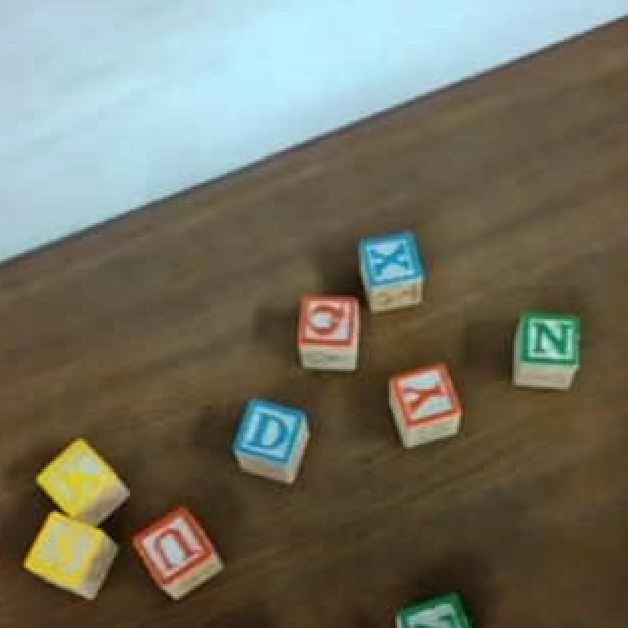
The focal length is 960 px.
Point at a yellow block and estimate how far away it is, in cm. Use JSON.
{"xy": [55, 548], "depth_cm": 47.6}
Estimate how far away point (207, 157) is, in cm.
57.9
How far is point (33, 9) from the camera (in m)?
0.44
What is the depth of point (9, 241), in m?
0.57
